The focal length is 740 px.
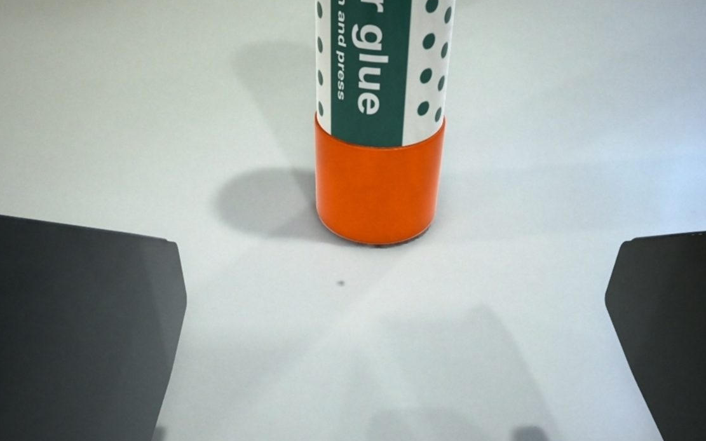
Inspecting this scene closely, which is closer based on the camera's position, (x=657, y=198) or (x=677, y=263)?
(x=677, y=263)

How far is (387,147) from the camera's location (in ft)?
0.494

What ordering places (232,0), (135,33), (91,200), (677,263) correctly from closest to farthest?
(677,263)
(91,200)
(135,33)
(232,0)

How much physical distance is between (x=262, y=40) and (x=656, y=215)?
0.475 ft

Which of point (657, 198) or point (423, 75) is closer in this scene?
point (423, 75)

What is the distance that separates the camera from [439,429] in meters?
0.127

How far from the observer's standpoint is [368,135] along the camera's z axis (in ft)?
0.490

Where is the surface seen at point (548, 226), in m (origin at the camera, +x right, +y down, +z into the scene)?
(0.046, 0.001, 0.174)

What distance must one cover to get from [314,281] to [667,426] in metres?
0.083

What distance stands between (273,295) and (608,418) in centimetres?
6.8

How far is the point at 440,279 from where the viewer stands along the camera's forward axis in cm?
15.8

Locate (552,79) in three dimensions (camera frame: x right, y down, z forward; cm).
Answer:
(6.3, -4.5, 23.6)

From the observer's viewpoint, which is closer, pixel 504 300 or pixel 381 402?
pixel 381 402

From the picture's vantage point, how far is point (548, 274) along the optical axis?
6.29 inches

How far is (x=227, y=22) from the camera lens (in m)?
0.270

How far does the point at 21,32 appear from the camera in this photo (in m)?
0.260

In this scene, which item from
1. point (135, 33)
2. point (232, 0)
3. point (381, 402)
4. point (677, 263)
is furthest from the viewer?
point (232, 0)

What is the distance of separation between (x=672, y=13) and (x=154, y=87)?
0.635ft

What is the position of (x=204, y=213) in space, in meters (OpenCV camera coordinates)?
(-0.035, -0.002, 0.175)

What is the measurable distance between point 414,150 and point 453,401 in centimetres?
5.1

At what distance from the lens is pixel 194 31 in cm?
26.3

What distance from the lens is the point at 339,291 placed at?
6.08 inches

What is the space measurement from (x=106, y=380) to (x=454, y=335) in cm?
8.5
